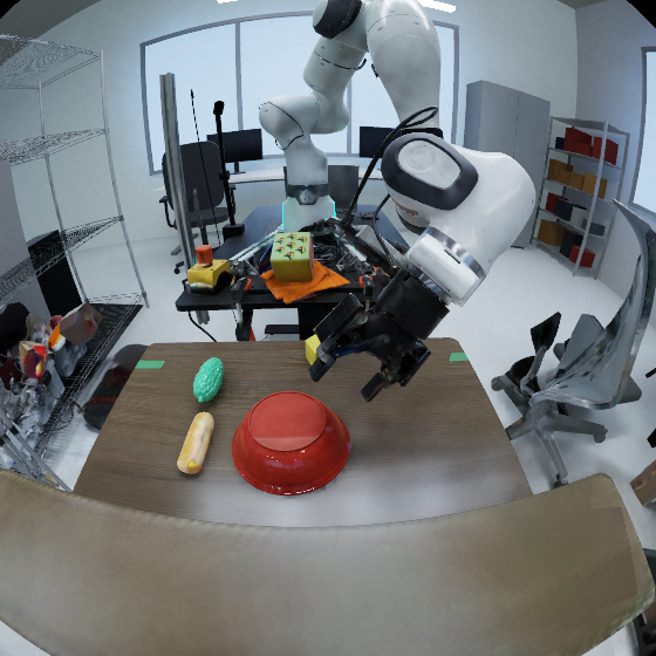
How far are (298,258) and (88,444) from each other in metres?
1.291

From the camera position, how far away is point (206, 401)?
0.441 m

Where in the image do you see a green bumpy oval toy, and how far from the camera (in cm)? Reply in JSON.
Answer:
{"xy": [204, 391], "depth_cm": 42.8}

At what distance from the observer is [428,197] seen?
295 mm

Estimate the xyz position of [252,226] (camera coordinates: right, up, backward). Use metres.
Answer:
(-0.287, 0.388, -1.130)

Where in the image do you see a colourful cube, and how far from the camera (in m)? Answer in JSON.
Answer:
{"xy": [295, 258], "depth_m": 0.598}

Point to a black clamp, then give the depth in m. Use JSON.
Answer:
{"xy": [244, 332], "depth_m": 0.632}

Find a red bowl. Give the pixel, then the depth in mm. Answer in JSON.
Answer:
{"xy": [307, 437], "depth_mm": 345}

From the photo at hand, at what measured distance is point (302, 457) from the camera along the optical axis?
0.330 m

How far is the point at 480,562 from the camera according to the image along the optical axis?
0.155m

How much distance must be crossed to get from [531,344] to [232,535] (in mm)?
2003

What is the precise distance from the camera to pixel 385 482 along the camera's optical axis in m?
0.346

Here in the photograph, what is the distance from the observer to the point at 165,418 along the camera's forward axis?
420 mm

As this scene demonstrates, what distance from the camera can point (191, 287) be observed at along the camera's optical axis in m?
0.663

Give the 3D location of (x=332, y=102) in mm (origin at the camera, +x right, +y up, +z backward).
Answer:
(12, 543, -619)

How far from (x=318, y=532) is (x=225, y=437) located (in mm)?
255

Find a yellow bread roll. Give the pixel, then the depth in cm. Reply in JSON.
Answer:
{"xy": [205, 424], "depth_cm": 39.1}

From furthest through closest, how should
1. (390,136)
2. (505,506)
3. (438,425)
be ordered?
(438,425) > (390,136) > (505,506)

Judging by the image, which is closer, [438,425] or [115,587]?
[115,587]

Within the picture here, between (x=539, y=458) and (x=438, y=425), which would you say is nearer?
(x=438, y=425)

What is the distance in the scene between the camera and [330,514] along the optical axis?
31.1cm

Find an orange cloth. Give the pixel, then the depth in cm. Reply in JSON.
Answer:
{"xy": [326, 281], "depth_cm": 66.6}

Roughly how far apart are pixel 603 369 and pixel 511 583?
0.988 meters
